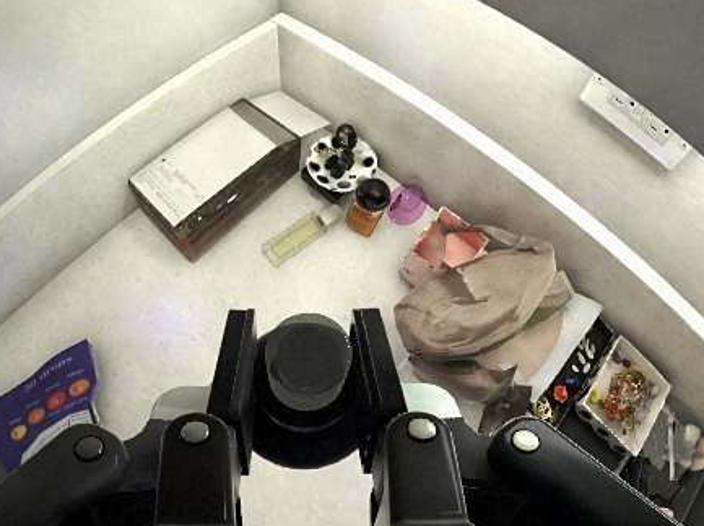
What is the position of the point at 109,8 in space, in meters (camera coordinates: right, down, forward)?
(-0.235, -0.250, 0.346)

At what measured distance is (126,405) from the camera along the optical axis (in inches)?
18.22

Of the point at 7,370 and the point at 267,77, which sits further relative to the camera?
the point at 267,77

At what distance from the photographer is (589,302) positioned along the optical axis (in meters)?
0.500

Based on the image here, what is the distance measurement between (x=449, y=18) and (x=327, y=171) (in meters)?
0.271

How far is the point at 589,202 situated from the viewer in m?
0.440

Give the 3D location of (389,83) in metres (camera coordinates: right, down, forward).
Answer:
(0.048, -0.212, 0.503)

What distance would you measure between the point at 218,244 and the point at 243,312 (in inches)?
18.84

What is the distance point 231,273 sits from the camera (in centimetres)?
54.7

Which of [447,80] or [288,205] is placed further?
[288,205]

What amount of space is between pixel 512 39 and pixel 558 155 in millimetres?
130

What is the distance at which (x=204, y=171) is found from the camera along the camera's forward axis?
20.59 inches

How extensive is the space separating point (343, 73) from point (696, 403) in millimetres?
647

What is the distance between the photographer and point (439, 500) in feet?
0.205

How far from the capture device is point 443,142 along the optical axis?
1.657ft

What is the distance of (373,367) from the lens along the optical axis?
9.3 cm

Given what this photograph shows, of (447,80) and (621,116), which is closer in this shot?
(621,116)
